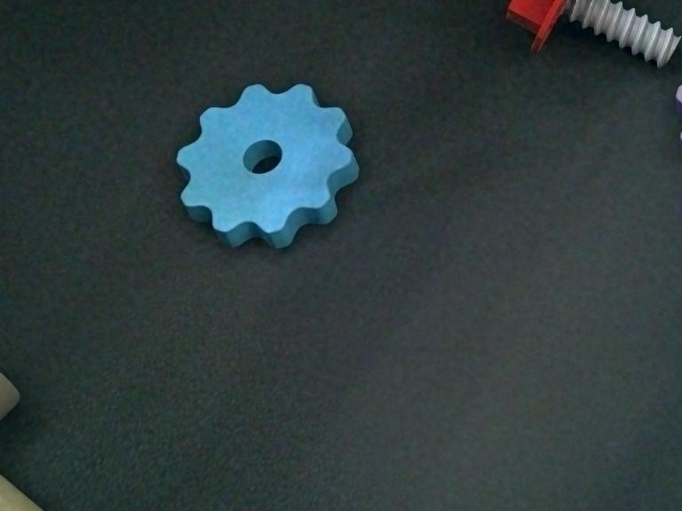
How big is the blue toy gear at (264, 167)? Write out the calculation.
Real size ≈ 5.3 cm
Endpoints: (187, 210), (348, 121)
Size in the image = √((348 − 187)² + (210 − 121)²) = 184 px
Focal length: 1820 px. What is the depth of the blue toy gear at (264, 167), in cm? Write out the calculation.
Distance from the camera = focal length × real size ÷ size in the image = 1820 × 5.3 ÷ 184 = 52.4 cm
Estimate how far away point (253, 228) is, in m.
0.515
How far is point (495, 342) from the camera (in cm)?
48.4
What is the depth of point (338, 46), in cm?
54.9
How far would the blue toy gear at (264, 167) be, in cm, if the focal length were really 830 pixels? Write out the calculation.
Distance from the camera = focal length × real size ÷ size in the image = 830 × 5.3 ÷ 184 = 23.9 cm
